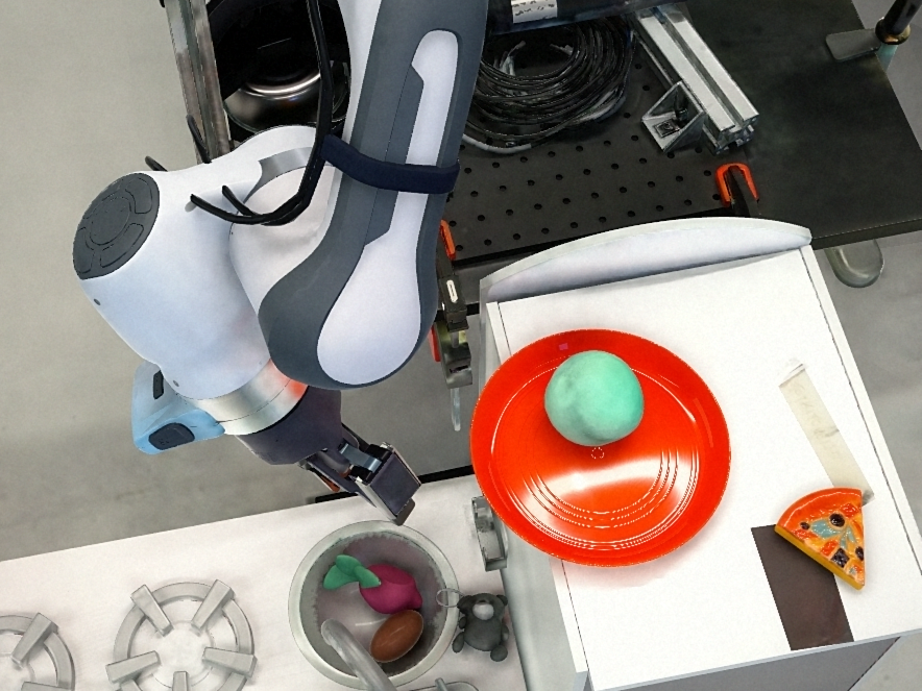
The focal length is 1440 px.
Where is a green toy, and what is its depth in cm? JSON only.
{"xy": [577, 389], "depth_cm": 98.9}
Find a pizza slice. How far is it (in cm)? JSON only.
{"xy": [830, 539], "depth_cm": 97.9}
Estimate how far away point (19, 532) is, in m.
1.897
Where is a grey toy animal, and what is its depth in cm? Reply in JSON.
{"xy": [477, 609], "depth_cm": 132.7}
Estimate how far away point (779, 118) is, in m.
1.300
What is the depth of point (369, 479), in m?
0.965
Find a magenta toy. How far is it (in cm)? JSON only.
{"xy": [377, 582], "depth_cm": 135.9}
